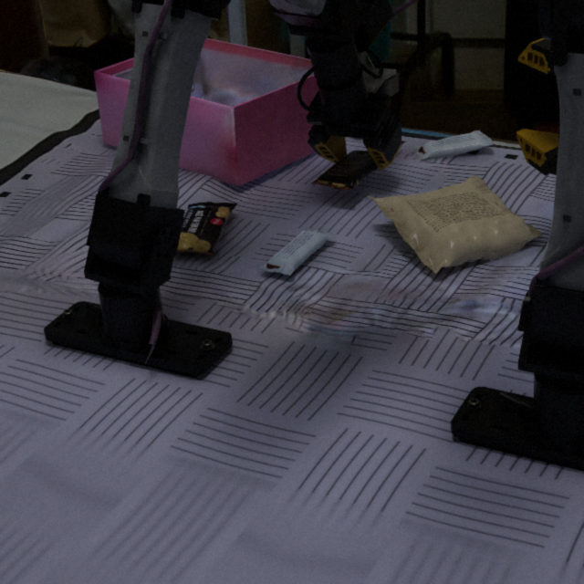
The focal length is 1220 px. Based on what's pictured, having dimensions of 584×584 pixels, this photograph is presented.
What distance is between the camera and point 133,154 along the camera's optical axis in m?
1.188

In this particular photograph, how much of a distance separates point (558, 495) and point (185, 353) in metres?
0.406

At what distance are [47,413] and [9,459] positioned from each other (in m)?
0.074

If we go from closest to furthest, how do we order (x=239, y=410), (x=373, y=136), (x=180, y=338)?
(x=239, y=410)
(x=180, y=338)
(x=373, y=136)

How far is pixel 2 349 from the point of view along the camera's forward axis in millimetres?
1297

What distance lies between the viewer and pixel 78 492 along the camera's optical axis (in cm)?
107.4

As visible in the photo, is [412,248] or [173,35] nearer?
[173,35]

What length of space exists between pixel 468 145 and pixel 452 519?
0.752m

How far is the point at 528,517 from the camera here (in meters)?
0.998

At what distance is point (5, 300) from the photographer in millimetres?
1390

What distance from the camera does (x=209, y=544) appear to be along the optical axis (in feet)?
3.282

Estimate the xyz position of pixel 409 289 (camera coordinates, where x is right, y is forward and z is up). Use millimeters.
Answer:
(129, 1339, 2)

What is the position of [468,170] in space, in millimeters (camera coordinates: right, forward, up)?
(232, 1605, 160)

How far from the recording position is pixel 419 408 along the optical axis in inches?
45.05

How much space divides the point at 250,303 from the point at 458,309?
0.746 feet

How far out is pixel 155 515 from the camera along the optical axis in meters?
1.038

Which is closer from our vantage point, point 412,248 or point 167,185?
point 167,185
